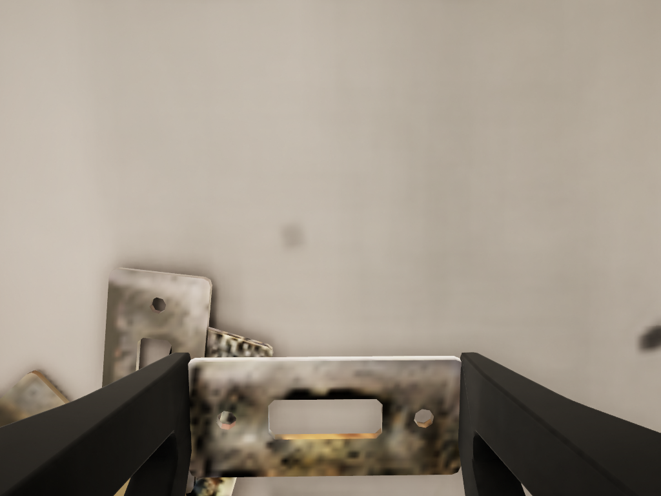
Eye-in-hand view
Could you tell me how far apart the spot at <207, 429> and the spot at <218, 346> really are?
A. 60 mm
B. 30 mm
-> B.
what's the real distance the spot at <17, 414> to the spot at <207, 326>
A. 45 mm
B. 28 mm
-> A.
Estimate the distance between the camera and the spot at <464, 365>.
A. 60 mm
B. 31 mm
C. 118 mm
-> C.
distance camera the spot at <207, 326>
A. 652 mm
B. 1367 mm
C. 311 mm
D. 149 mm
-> D.
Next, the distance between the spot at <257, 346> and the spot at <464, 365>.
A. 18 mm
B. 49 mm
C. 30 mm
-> B.
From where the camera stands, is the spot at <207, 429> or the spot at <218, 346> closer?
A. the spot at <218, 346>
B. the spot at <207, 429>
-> B.
